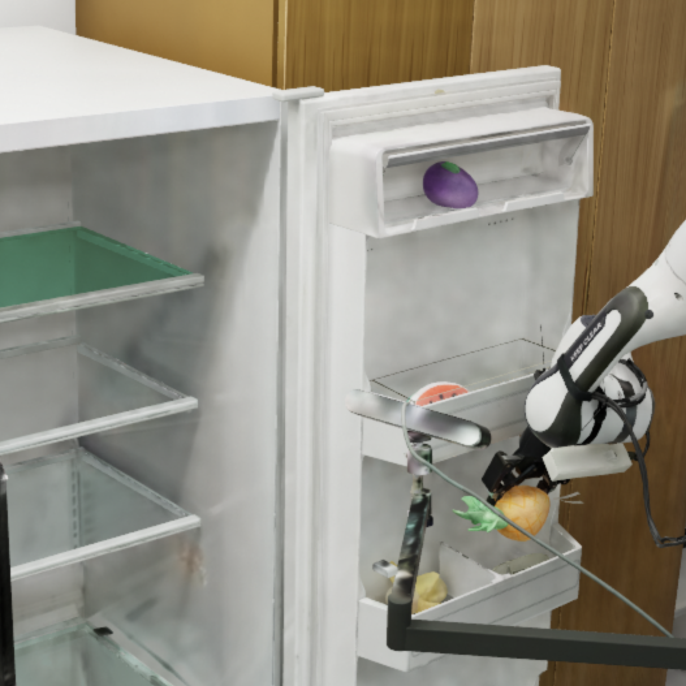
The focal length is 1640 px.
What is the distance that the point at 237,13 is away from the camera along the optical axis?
2.48m

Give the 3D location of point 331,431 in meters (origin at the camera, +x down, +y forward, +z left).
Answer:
(0.130, 2.405, 0.017)

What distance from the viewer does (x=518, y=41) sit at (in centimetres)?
269.8

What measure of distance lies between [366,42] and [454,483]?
95.9cm

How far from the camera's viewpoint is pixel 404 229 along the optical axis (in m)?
2.29

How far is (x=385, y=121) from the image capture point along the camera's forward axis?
235.2 centimetres

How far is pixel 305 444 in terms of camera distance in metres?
2.41

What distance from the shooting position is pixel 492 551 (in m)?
2.77

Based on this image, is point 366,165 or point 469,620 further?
point 469,620

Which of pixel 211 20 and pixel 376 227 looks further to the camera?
pixel 211 20

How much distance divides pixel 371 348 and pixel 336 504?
23.9 cm

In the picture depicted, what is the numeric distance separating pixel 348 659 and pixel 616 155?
1.05m

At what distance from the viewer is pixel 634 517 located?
3287 millimetres

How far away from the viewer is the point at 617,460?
90.27 inches

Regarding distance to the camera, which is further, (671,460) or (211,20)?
(671,460)

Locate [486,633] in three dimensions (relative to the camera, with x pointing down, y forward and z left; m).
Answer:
(0.289, 1.617, -0.142)

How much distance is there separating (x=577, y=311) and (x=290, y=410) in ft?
2.60

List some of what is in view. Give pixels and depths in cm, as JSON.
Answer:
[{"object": "purple eggplant plush toy", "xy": [443, 177], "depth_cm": 235.8}]
